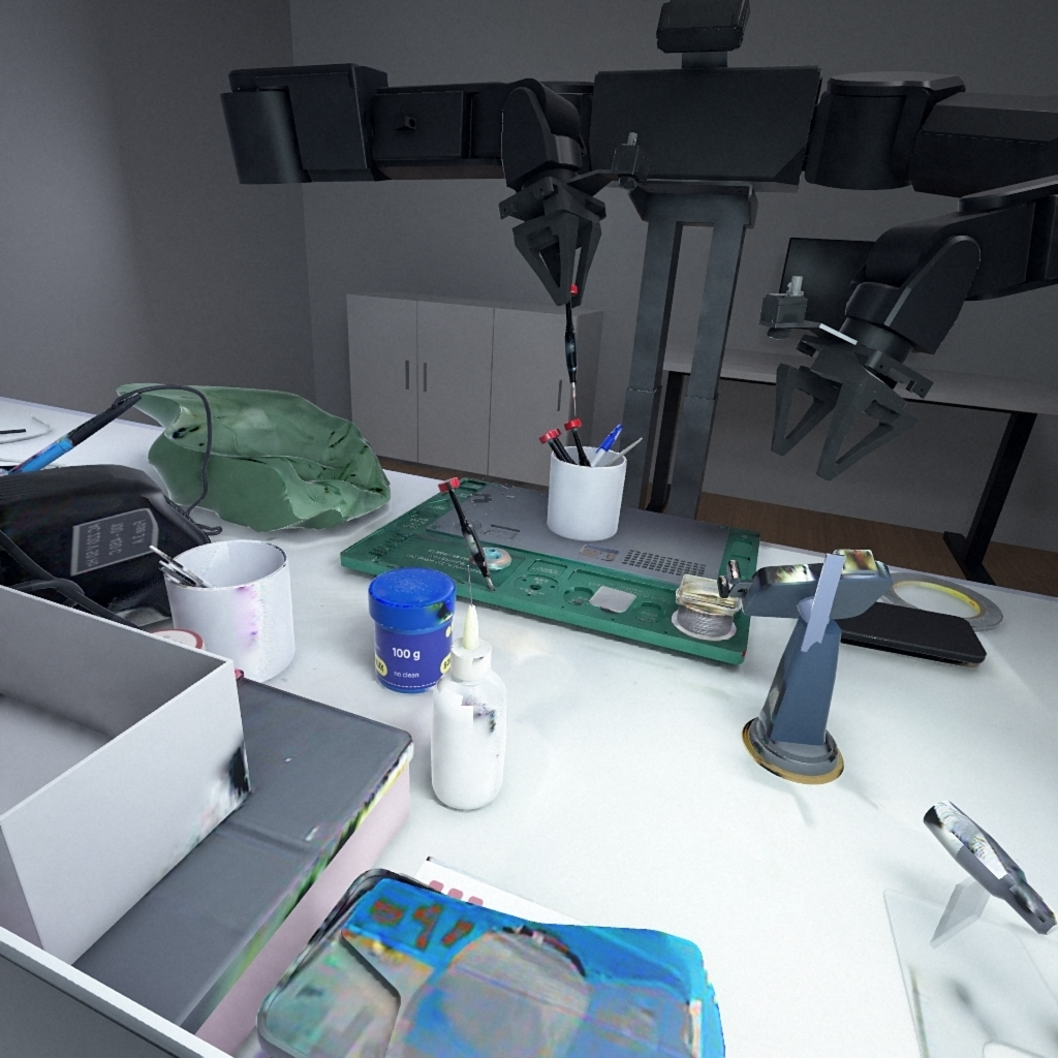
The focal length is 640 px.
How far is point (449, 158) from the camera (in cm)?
66.5
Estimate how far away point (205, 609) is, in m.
0.444
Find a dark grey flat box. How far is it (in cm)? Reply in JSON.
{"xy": [214, 926], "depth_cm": 24.3}
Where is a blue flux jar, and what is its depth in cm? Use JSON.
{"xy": [410, 664], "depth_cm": 47.1}
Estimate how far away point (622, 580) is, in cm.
63.7
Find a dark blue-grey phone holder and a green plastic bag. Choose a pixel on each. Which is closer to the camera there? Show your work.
Dark blue-grey phone holder: pixel (799, 740), depth ≈ 43.6 cm
Green plastic bag: pixel (330, 467), depth ≈ 77.9 cm
Compare the depths: 43.6 < 77.9
Closer: dark blue-grey phone holder
